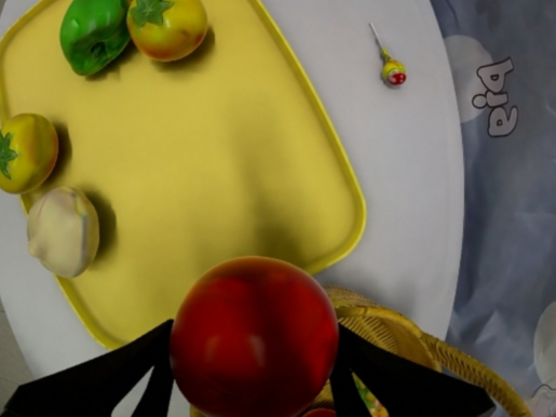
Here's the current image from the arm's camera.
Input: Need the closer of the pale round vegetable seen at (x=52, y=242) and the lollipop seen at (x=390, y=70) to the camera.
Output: the pale round vegetable
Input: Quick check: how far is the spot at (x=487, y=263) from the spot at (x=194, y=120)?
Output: approximately 38.1 centimetres
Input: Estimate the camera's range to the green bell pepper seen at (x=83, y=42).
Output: approximately 13.6 centimetres
